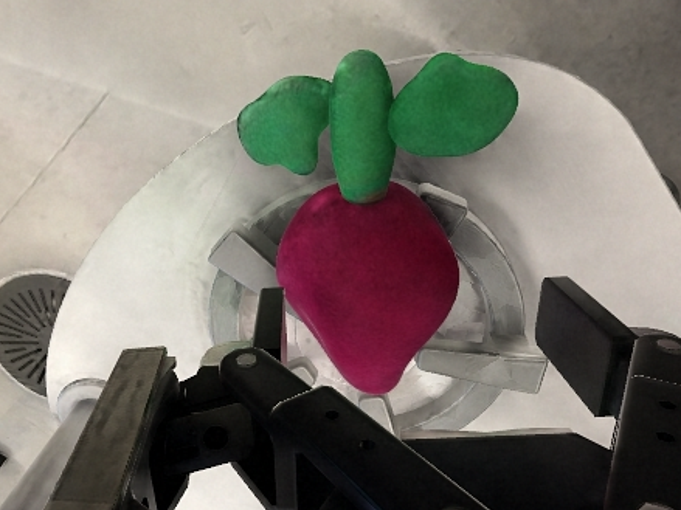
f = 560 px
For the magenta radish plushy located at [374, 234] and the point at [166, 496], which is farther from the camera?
The magenta radish plushy located at [374, 234] is the more distant one.

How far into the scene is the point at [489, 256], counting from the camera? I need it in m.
Roughly 0.217 m from the viewpoint.

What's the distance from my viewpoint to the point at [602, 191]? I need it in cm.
I'd say 21.8 cm.

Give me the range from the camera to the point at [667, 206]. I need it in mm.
That's 219 mm.

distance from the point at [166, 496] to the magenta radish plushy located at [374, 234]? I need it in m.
Best guess: 0.096 m.

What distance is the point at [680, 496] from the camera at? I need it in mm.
It's about 78 mm away.

